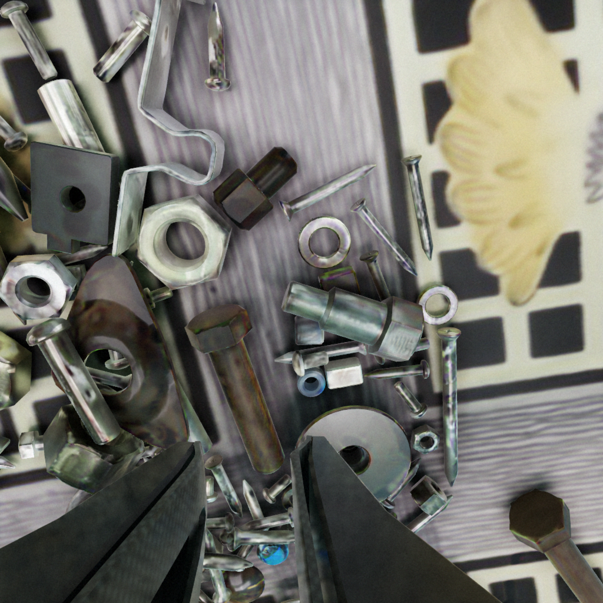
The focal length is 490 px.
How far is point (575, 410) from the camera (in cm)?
14.1
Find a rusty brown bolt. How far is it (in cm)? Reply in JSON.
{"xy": [221, 338], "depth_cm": 11.4}
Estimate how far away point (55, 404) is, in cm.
13.3
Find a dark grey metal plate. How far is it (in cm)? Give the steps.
Position in the image: (57, 222)
Endpoints: (69, 253), (75, 147)
Apparent span = sqrt((75 - 69)^2 + (253 - 147)^2) = 106 px
Actual span ≈ 2.3 cm
Depth = focal length * actual span / apparent span = 490 * 2.3 / 106 = 10.6 cm
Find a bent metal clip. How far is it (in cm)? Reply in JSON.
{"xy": [135, 189], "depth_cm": 10.8}
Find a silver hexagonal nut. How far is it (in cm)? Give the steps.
Position in the image: (13, 291)
Endpoints: (36, 254), (40, 319)
Apparent span = sqrt((40 - 36)^2 + (319 - 254)^2) = 65 px
Actual span ≈ 1.5 cm
Depth = focal length * actual span / apparent span = 490 * 1.5 / 65 = 11.3 cm
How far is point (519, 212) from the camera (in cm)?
12.3
